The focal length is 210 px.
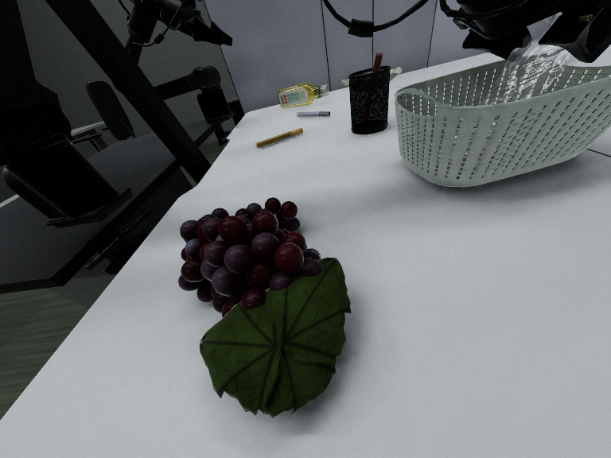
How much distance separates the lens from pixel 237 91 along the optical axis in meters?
0.98

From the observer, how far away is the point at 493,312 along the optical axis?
14.7 cm

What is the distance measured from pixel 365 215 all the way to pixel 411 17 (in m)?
1.08

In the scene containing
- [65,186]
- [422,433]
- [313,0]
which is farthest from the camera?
[313,0]

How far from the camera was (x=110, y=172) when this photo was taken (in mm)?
619

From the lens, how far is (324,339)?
0.12 meters

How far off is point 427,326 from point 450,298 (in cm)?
3.2

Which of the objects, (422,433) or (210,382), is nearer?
(422,433)

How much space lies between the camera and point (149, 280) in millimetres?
246

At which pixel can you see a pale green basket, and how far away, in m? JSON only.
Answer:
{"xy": [534, 149], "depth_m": 0.212}

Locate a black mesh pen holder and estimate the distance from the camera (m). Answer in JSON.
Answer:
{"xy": [374, 84], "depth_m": 0.397}

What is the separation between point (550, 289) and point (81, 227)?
2.141 feet

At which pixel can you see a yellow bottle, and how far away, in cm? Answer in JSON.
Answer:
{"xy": [291, 95], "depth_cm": 81.4}

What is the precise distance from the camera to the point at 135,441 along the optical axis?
134mm

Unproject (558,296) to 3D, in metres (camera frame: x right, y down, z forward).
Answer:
(0.180, 0.048, 0.147)

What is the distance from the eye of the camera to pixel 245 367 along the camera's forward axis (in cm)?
11.0

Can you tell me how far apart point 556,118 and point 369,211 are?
183 millimetres

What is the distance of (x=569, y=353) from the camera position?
0.12 m

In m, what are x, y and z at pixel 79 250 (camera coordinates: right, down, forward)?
(-0.365, 0.035, 0.332)

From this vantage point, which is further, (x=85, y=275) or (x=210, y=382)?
(x=85, y=275)
